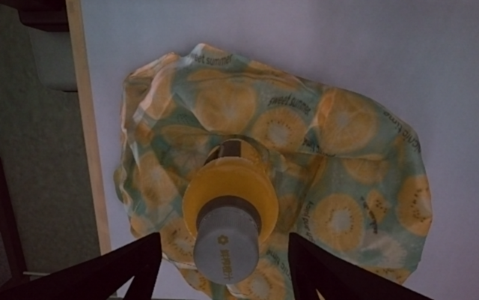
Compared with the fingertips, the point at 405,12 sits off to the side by 16 cm to the right.
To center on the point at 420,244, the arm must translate right.
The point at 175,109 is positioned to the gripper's left.
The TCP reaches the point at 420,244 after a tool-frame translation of 15 cm to the right, 5 cm down and 6 cm forward.
